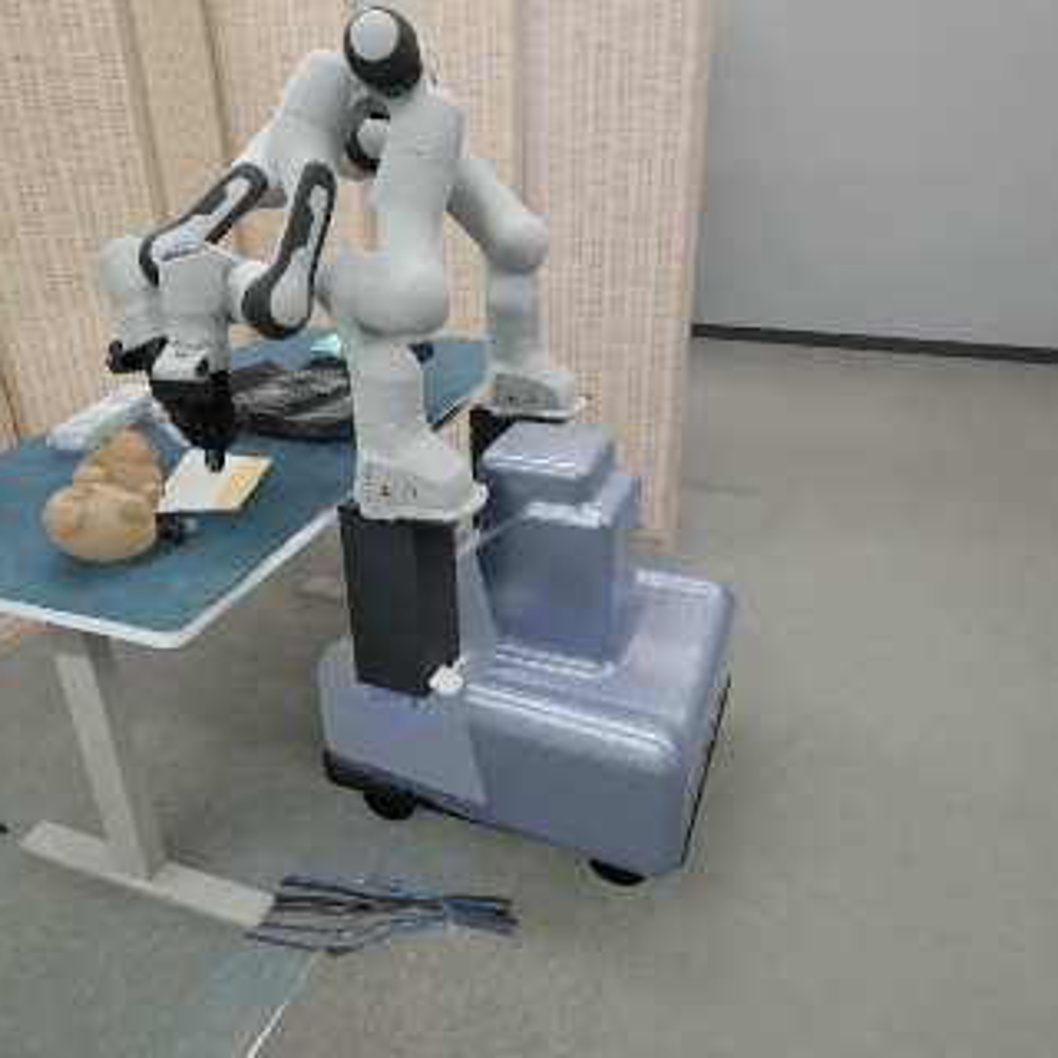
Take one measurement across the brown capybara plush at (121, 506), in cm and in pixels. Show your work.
Physical span ≈ 15.6 cm
Opposite edges: (76, 466), (155, 535)
Span in pixels = √((155 - 76)² + (535 - 466)²) = 105 px
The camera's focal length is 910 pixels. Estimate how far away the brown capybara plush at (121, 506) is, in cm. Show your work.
Distance from the camera = focal length · physical span / span in pixels = 910 · 15.6 / 105 = 135.2 cm
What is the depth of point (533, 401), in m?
1.83
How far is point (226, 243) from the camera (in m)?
2.72
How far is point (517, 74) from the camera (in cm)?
240.6
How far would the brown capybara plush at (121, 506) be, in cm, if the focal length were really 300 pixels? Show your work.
Distance from the camera = focal length · physical span / span in pixels = 300 · 15.6 / 105 = 44.6 cm
